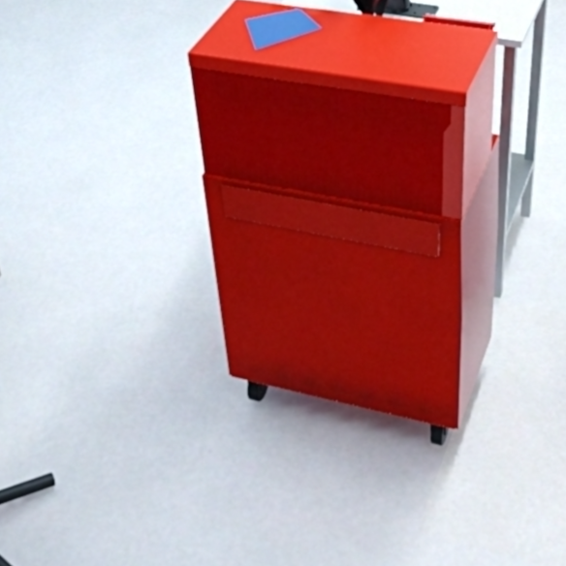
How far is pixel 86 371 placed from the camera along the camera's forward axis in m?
3.188

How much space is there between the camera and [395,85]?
2.217 meters

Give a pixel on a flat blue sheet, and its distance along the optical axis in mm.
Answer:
(286,24), 2423 mm

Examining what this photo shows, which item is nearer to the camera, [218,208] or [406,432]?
[218,208]

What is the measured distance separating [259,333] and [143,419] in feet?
1.428

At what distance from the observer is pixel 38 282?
3497mm

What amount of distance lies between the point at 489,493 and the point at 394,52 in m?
1.117

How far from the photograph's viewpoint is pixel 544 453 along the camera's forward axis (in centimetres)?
284.8

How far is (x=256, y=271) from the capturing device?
269.7cm

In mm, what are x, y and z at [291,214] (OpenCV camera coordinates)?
(18, -153, 2533)

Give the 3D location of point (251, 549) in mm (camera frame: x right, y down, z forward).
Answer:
(-72, 618, 2700)

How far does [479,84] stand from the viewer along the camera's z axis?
7.481 ft

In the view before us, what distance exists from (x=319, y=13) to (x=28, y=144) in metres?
1.915

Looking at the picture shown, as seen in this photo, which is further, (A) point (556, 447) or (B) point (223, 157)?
(A) point (556, 447)

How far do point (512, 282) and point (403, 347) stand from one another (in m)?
0.791

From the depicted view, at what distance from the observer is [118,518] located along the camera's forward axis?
9.174ft

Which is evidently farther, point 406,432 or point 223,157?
point 406,432

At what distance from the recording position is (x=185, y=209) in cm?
372.7
